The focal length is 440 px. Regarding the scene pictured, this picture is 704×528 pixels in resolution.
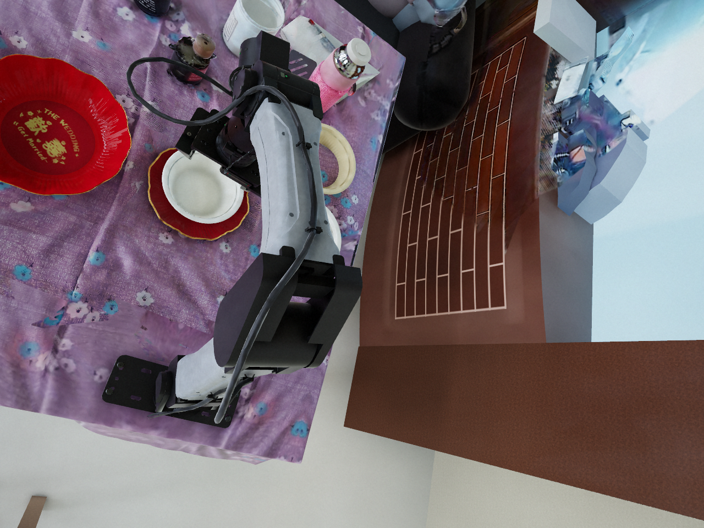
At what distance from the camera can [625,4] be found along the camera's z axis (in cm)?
149.4

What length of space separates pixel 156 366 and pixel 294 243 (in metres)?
0.446

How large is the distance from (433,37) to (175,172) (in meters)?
1.165

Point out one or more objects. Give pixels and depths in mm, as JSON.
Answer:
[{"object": "dark grey stand", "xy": [311, 64], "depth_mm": 827}, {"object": "beige bowl", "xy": [338, 142], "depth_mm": 938}]

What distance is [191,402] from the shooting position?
561 mm

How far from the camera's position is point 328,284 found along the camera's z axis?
0.385 metres

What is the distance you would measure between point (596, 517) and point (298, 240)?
1.503 metres

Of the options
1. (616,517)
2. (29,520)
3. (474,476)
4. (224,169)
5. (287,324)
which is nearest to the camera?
(287,324)

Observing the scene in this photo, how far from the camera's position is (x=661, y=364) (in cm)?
89.3

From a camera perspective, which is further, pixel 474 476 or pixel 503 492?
pixel 474 476

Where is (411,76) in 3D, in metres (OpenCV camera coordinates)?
(0.205, -0.651, 1.518)

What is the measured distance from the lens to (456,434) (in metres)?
1.260

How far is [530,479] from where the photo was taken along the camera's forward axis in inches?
61.34

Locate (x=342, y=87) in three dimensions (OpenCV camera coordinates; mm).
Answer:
(-19, -348, 862)

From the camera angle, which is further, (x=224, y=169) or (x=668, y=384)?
(x=668, y=384)

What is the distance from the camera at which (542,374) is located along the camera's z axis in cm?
110.4

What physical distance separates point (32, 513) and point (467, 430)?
1.121 meters

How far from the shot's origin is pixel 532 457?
41.40 inches
